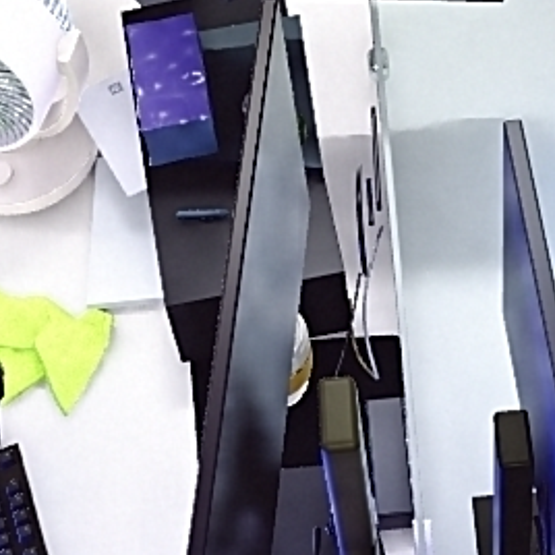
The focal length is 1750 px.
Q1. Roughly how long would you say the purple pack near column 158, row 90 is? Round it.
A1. approximately 16 cm

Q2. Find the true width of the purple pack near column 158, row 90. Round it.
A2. approximately 8 cm

